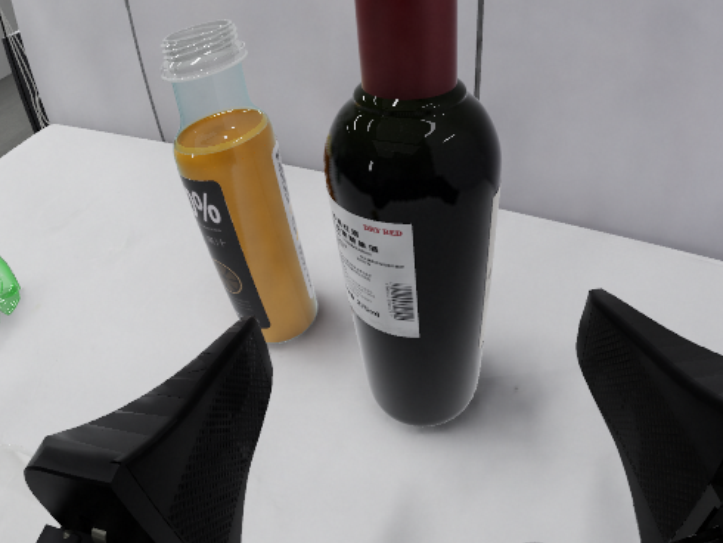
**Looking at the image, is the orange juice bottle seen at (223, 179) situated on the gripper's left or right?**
left

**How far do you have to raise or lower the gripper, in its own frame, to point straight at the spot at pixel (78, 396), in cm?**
11.4 cm down

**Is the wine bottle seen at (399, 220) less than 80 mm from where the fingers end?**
yep

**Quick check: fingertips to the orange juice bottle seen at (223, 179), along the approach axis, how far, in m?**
0.087 m

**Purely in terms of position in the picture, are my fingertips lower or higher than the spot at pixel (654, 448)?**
higher

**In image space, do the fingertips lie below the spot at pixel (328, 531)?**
nope

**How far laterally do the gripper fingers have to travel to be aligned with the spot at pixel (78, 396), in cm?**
22.5 cm to the left

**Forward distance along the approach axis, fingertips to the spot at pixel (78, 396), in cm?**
7.4 cm

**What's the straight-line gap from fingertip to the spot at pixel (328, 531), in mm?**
134 mm

